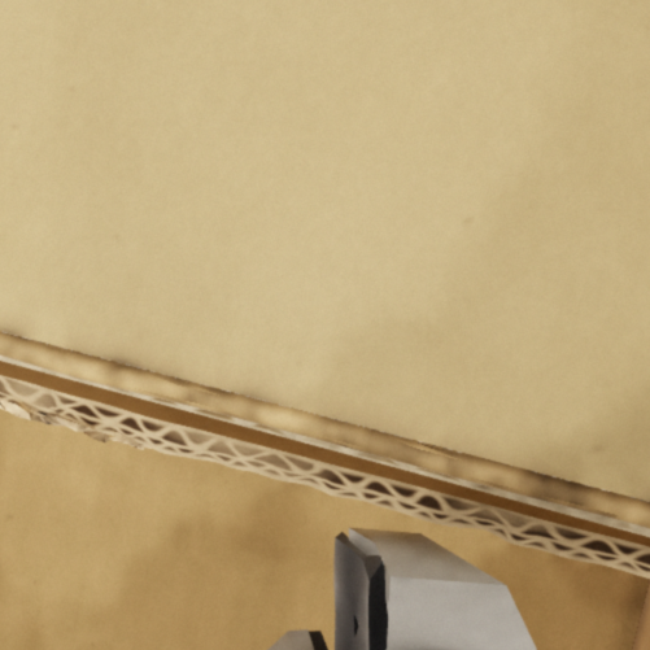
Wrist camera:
> Give me the depth of pixel x=618, y=227. I need it in meters. No need to be exact. Number only.
0.12
> So how far away from us is pixel x=336, y=75 in this picture? I need it in meters. No need to be exact. Number only.
0.13
> What's the camera's distance to pixel x=334, y=267? I need it in meters. No need to be exact. Number only.
0.13
> Would you say pixel x=587, y=297 lies more than 0.2 metres from where the camera is? Return a boolean.
false
> What is the distance between the camera and pixel x=352, y=479? I need it in meters. No need to be exact. Number only.
0.13
> what depth is pixel x=248, y=260 at
I need it in meters. No need to be exact. Number only.
0.13
